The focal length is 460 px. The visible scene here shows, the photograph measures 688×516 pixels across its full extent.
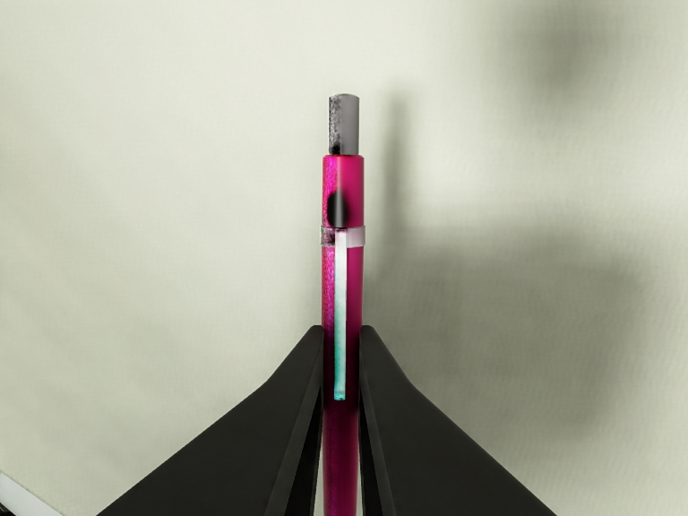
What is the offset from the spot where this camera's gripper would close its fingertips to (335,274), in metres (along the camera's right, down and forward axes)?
(-0.001, -0.018, -0.013)

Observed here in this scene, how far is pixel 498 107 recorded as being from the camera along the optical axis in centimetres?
14.2

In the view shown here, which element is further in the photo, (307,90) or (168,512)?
(307,90)

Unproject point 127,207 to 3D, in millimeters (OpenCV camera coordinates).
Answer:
(-70, -16, 150)

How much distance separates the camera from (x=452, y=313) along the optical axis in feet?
0.505

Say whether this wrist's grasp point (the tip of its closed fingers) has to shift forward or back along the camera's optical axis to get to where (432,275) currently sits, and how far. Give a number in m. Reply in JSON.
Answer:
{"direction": "forward", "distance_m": 0.035}

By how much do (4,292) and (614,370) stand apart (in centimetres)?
20.7

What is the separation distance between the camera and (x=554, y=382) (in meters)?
0.157

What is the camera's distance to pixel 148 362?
0.522 feet

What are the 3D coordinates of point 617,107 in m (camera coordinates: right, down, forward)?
(0.084, -0.046, 0.142)

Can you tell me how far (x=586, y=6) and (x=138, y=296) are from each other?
16.7 cm

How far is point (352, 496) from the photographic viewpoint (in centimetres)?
11.7

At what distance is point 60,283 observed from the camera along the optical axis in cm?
15.5

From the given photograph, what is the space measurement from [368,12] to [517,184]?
2.74 inches

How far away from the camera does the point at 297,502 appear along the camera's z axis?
0.091 meters

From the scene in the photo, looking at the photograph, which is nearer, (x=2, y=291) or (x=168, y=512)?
(x=168, y=512)

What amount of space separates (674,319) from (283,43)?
0.505 feet

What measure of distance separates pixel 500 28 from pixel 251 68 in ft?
0.250

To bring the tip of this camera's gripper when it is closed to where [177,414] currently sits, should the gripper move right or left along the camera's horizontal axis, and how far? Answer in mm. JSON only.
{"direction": "left", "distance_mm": 58}

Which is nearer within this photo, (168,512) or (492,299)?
(168,512)

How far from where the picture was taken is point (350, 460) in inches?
4.50

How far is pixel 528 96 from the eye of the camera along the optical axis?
14.2 centimetres

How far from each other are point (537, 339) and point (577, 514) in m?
0.068

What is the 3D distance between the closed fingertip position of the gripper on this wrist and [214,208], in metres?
0.065

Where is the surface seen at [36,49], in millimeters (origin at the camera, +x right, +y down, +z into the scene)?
(-95, -64, 142)
